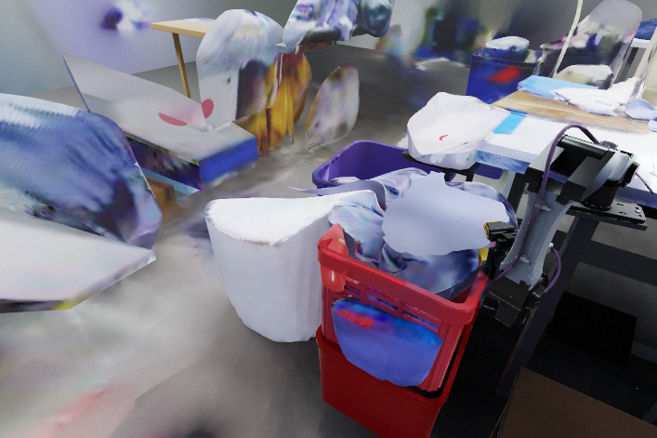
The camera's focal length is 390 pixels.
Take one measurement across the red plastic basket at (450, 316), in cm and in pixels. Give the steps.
Physical size ≈ 35.5 cm
Edges: (321, 279), (461, 333)
Size in pixels = √((461 - 321)² + (333 - 279)²) = 150 px
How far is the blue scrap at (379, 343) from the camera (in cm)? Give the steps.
Physical size ≈ 25.4 cm
Edges: (333, 323), (432, 366)
Size in pixels = √((432 - 333)² + (366 - 323)²) = 108 px
Depth = focal length × physical size / size in pixels = 390 × 25.4 / 108 = 91.7 cm
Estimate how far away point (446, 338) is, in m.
0.86
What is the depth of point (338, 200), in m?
1.10
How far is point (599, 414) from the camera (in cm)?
81.6
